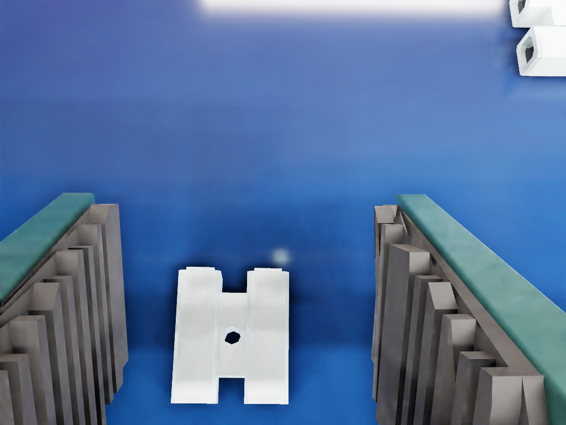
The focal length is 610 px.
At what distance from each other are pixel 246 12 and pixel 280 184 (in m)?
0.036

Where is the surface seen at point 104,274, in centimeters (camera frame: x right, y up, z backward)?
(-2.1, -0.7, -7.2)

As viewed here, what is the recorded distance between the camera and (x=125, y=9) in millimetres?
118

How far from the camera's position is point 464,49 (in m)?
0.120

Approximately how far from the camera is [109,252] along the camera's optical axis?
0.239 ft

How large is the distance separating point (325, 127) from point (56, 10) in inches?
2.24

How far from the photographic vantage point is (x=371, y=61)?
4.64 inches

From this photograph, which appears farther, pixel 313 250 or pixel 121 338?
pixel 313 250

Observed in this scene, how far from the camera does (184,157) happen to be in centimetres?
11.0

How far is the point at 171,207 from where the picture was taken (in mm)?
107

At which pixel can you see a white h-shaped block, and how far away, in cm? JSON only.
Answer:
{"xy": [251, 320], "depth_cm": 9.4}

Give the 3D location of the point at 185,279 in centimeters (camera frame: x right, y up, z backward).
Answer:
(-1.5, -1.0, -9.5)

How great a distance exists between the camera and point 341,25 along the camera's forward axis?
120 millimetres

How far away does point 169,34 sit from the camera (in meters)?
0.117

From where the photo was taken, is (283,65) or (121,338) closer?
(121,338)

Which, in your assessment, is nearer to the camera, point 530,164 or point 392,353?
point 392,353

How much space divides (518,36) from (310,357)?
0.075 m

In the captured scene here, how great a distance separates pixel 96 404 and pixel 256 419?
3.5cm
